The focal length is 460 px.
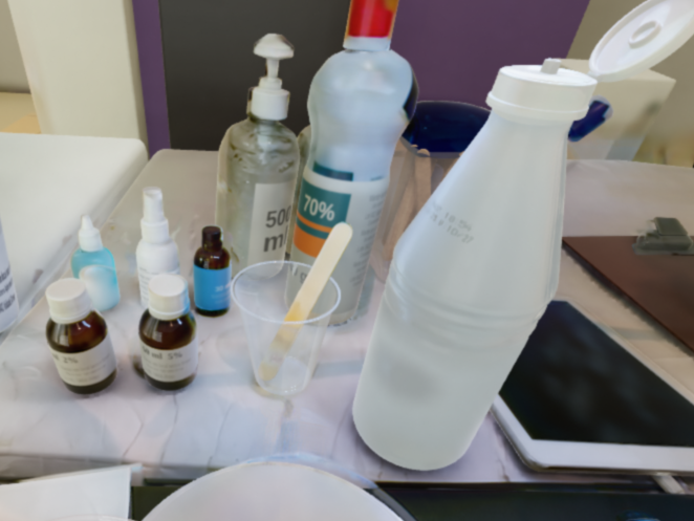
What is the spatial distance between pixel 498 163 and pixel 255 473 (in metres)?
0.175

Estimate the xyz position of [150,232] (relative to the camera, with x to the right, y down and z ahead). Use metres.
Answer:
(-0.173, -0.022, 0.379)

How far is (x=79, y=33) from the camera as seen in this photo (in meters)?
1.634

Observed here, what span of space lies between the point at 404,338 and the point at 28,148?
740mm

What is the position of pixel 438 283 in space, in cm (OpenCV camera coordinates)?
(3.8, 1.4, 23.2)

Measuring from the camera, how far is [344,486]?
21.4 centimetres

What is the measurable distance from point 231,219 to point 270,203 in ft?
0.140

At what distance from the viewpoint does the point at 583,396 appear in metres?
0.379

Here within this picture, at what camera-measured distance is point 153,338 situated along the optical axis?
287 millimetres

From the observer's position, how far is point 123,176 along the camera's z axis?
67.5 cm

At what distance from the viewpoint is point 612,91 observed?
99.4 cm

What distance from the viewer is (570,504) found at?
0.273 m

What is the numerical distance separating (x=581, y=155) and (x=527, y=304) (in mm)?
901

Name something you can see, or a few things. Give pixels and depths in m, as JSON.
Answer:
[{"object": "tablet", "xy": [569, 426], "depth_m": 0.345}, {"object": "white plastic bottle", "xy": [501, 222], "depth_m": 0.222}]

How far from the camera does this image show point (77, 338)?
27.0cm
